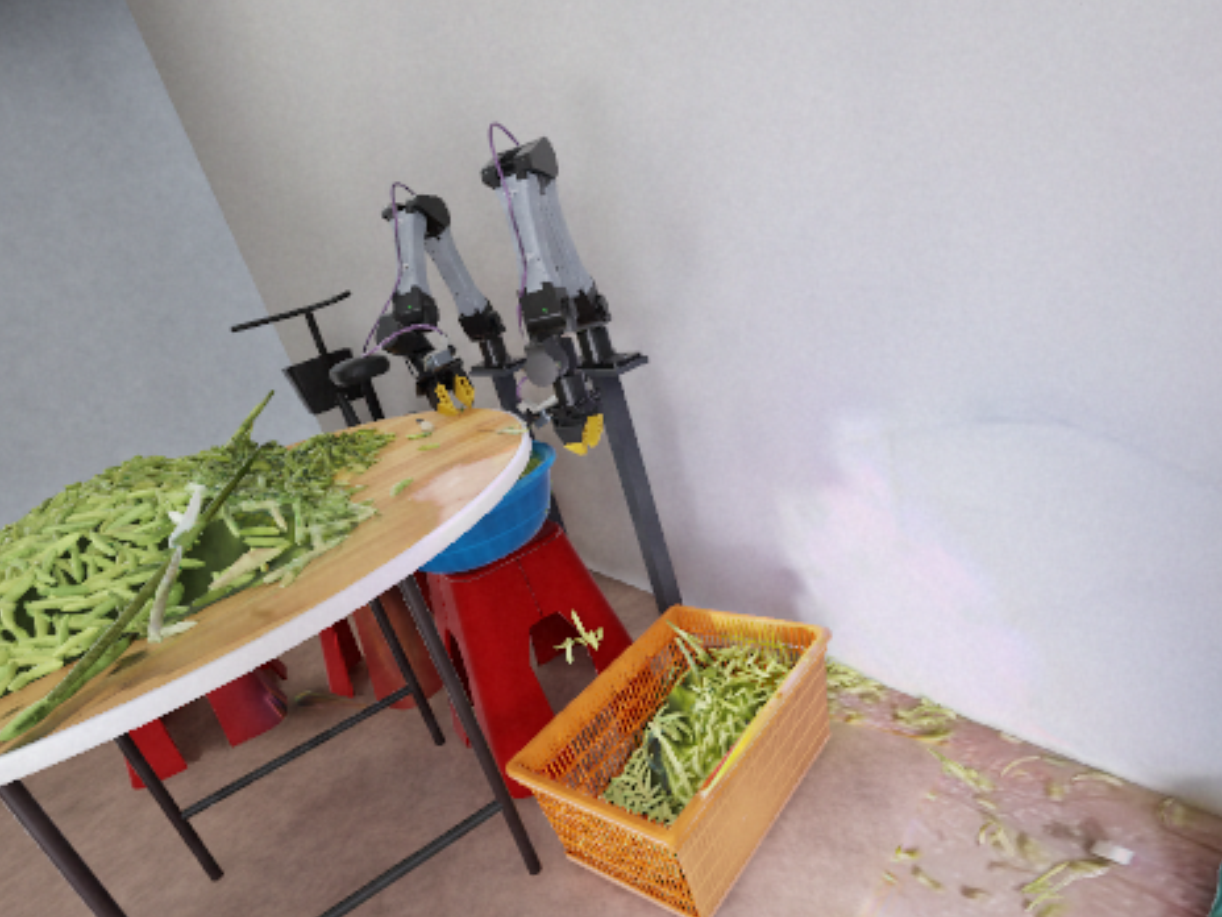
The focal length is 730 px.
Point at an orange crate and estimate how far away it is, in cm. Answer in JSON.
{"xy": [712, 855], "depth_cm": 111.8}
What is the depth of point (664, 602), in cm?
164.1
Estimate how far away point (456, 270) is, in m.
1.644
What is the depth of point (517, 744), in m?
1.489
